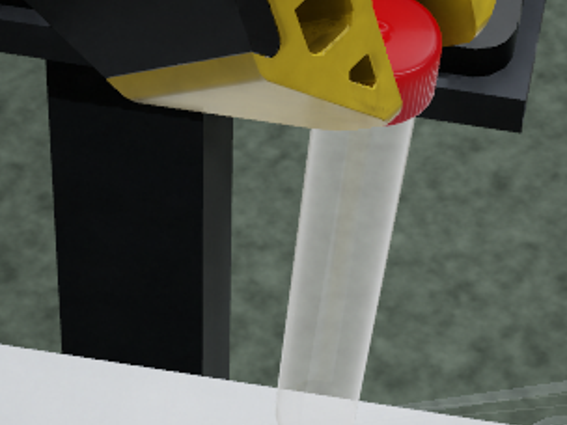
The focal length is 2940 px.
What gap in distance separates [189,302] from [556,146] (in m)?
0.720

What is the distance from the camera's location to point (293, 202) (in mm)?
1502

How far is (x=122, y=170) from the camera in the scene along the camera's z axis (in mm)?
795

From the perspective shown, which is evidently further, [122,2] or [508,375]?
[508,375]

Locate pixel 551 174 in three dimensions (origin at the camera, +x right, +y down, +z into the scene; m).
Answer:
(0.138, -0.020, 1.517)

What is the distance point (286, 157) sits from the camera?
1.522 metres

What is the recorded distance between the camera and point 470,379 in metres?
1.429

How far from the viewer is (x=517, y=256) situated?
1481mm

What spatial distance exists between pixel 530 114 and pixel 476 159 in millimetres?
44

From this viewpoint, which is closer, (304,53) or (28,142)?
(304,53)

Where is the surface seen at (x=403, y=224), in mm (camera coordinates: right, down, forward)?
(61, 6, 1493)

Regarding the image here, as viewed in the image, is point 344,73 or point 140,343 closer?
point 344,73

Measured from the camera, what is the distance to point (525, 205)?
1.503m

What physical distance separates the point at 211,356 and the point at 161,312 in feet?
0.127

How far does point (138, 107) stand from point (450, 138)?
76.8 cm

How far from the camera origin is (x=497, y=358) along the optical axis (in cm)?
143.7

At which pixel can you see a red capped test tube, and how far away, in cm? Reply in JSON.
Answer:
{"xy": [329, 252], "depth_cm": 48.9}

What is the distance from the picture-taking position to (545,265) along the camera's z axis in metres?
1.477
